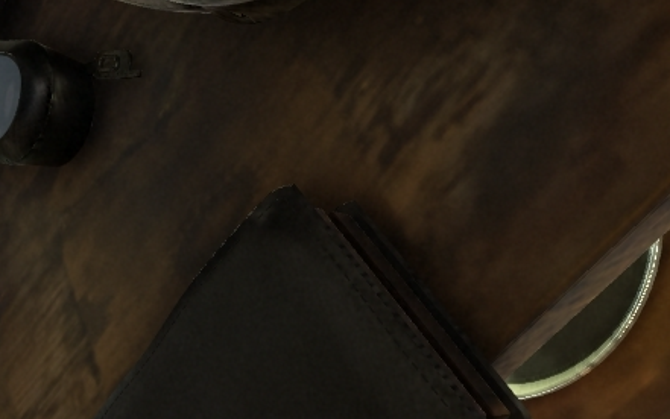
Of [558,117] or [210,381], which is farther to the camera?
[210,381]

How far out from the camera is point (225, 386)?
0.670 feet

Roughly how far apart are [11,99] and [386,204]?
136mm

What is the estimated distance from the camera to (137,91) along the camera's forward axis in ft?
0.911

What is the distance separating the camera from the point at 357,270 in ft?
0.608

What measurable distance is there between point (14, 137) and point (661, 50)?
0.627 feet

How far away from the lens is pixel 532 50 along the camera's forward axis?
0.193 metres

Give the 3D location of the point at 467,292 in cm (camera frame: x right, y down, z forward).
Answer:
(2.8, 1.8, 19.5)

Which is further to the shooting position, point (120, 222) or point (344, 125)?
point (120, 222)

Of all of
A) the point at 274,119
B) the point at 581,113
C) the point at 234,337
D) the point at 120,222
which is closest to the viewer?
the point at 581,113

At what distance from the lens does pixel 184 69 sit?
26.5 centimetres

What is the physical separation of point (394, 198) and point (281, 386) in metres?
0.051

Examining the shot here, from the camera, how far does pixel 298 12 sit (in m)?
0.238

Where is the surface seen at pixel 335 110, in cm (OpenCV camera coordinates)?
(0.0, -2.5, 22.6)

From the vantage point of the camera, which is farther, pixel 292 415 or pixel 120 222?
pixel 120 222

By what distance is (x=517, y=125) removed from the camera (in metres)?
0.193

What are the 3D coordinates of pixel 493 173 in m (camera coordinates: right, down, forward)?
(0.034, -0.008, 0.195)

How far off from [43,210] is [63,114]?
0.041 meters

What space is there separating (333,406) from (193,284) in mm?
52

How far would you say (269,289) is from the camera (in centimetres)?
19.9

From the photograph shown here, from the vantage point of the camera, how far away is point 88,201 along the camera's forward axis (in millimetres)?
286

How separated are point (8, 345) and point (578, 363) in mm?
334

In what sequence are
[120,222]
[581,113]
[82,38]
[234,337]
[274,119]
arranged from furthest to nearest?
[82,38], [120,222], [274,119], [234,337], [581,113]
